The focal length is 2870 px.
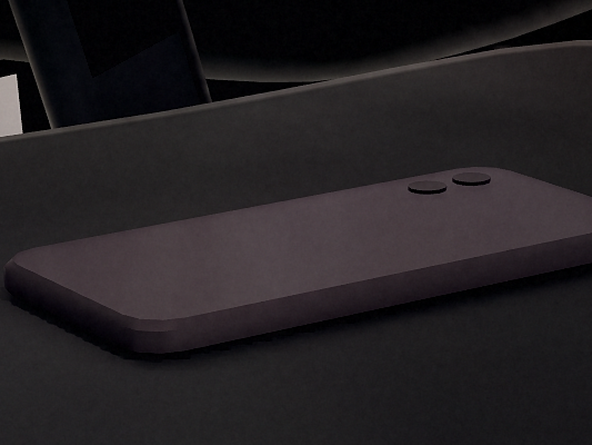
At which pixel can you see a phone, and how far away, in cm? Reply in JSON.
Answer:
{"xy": [176, 303], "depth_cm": 63.7}

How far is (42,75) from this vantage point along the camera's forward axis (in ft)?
2.985

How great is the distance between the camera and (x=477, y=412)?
1.940 ft

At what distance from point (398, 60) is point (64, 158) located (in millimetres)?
412

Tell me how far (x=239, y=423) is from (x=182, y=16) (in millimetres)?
357

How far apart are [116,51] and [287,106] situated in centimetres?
7.4

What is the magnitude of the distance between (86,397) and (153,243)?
0.286ft

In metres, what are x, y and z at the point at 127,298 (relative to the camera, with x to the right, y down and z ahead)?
(-0.038, 0.017, 0.641)

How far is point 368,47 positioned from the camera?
117.1cm

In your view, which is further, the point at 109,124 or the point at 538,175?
the point at 109,124

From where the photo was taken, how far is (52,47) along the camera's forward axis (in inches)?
35.49

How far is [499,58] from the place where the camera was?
3.025ft

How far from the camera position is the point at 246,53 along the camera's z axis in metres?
1.171

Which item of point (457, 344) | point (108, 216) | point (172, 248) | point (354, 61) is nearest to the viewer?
point (457, 344)

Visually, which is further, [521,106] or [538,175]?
[521,106]

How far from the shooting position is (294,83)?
1.375 meters

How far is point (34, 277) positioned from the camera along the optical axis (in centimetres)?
66.1

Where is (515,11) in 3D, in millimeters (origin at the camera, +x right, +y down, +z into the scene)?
(94, -90, 1231)
